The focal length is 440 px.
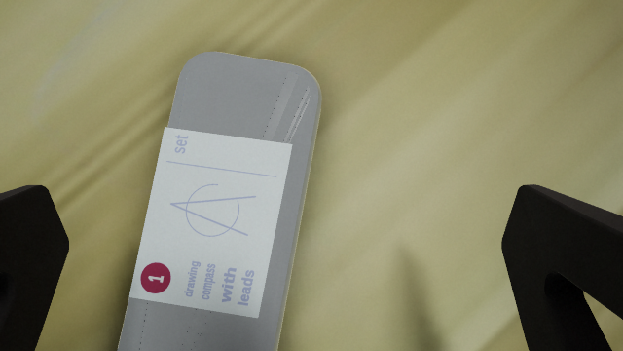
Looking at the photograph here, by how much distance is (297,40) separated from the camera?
0.148m

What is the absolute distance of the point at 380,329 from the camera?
0.447 feet

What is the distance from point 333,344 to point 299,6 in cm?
11.1

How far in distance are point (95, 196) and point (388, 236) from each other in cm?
9.4

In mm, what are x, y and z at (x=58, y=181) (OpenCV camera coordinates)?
(-81, 2, 142)

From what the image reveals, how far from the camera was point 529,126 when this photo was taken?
0.145 metres

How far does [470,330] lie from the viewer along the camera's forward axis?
13.6 centimetres

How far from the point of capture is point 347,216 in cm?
14.1

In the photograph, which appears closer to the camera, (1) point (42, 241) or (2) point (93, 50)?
(1) point (42, 241)

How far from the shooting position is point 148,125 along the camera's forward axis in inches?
5.67

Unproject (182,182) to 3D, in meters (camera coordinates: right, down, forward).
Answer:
(-0.036, 0.002, 0.124)

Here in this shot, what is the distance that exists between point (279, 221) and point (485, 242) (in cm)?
6.7

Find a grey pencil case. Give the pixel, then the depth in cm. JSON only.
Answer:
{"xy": [232, 267], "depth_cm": 12.1}

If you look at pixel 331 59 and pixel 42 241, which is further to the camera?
pixel 331 59

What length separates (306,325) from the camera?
5.37 inches

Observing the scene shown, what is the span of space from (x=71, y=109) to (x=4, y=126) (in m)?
0.022

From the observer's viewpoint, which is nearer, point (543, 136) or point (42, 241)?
point (42, 241)

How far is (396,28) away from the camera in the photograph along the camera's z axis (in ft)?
0.488
